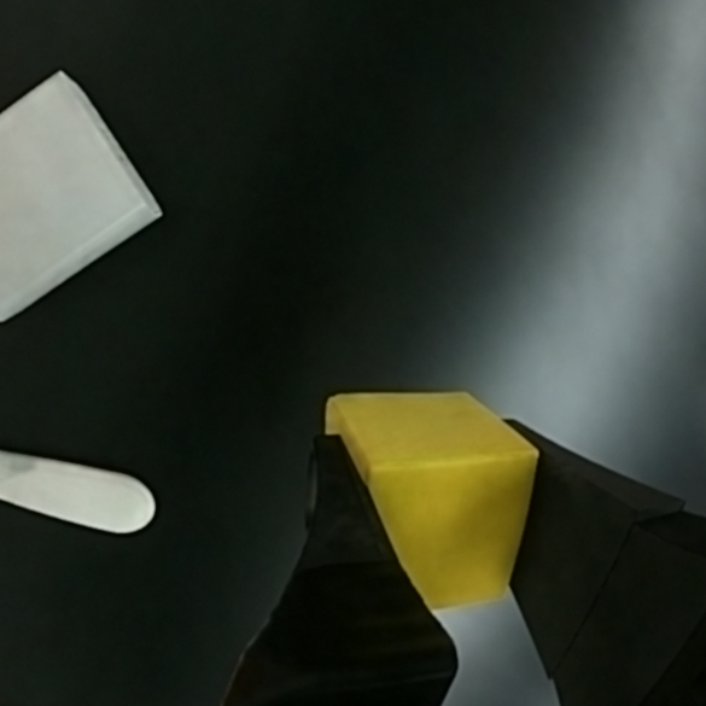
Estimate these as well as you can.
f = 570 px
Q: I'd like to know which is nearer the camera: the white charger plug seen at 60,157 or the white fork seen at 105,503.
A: white charger plug
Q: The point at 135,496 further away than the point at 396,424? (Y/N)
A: Y
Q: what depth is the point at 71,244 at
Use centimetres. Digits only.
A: 12.1
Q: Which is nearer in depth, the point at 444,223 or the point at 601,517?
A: point at 601,517
